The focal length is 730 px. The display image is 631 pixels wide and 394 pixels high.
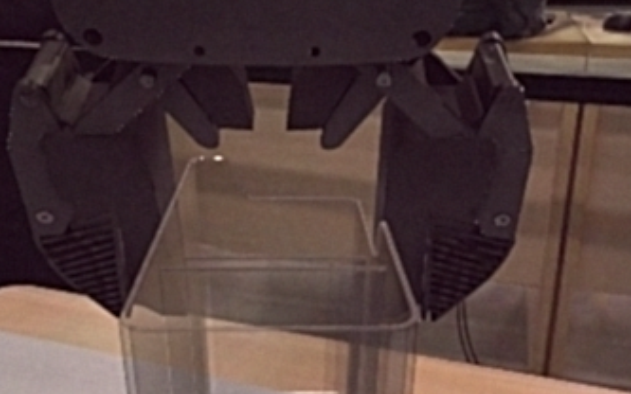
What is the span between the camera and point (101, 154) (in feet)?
0.610

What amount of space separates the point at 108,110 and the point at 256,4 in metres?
0.054

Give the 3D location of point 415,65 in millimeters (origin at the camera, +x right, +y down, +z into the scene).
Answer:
(25, -32, 180)

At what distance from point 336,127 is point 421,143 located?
0.072 feet

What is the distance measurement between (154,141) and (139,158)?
0.035ft

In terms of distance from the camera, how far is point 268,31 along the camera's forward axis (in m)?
0.148

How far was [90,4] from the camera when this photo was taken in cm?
14.5

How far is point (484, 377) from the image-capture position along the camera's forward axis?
1.531ft

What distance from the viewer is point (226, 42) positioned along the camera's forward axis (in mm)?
150

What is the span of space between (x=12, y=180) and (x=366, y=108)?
138.4 cm

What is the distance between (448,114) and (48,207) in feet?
0.363

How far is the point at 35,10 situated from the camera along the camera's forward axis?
1.249m

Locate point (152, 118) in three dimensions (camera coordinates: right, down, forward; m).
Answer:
(-0.044, -0.021, 0.199)

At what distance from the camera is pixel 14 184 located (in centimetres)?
142.8

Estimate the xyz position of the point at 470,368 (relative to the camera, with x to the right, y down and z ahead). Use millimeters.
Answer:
(103, 113, 477)

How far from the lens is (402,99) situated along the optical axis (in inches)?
6.90

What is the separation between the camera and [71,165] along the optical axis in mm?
189
